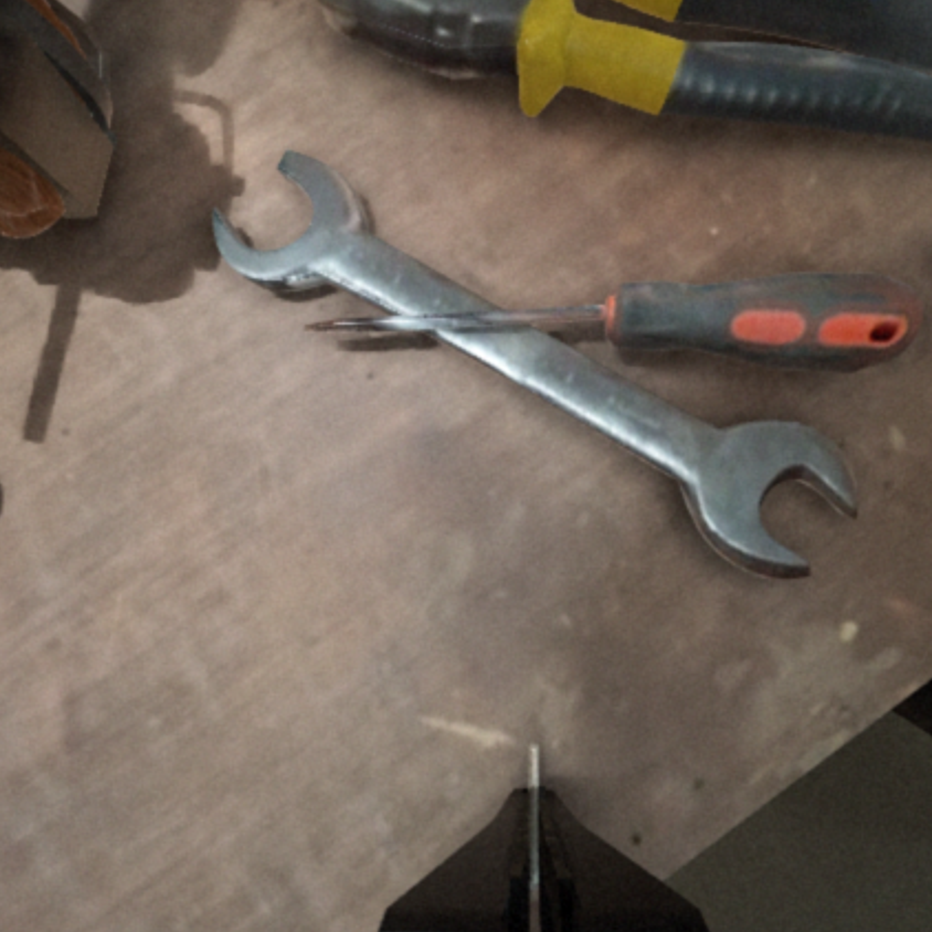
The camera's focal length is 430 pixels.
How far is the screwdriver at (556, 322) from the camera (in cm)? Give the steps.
Actual size ≈ 17.7 cm
Endpoints: (314, 322), (920, 322)
Size in the image = 920 − 314 = 606 px
Distance = focal length × actual size ÷ size in the image = 430 × 17.7 ÷ 606 = 12.6 cm
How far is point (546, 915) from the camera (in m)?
0.114
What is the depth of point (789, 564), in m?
0.140
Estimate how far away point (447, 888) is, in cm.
8.1
